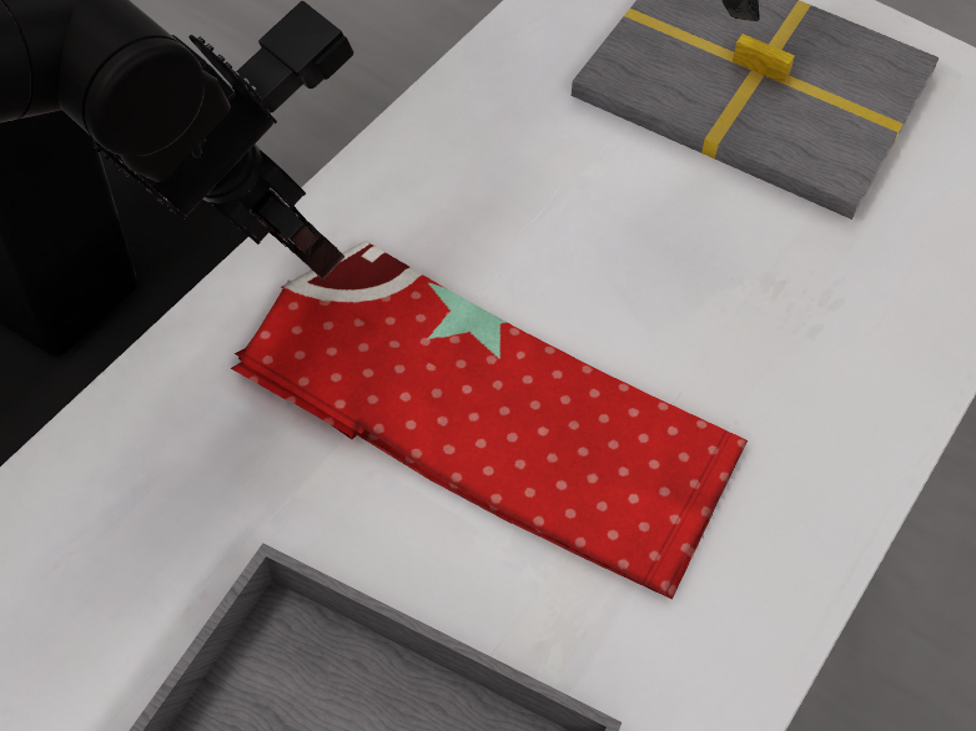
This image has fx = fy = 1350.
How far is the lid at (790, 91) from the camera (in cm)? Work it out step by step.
True size ≈ 29.7 cm
Edges: (621, 17), (896, 138)
Size in pixels = √((896 − 621)² + (138 − 17)²) = 300 px
Depth = focal length × true size / size in pixels = 1350 × 29.7 / 300 = 133.7 cm
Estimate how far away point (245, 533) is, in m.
1.015
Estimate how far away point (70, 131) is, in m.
1.472
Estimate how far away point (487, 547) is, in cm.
102.7
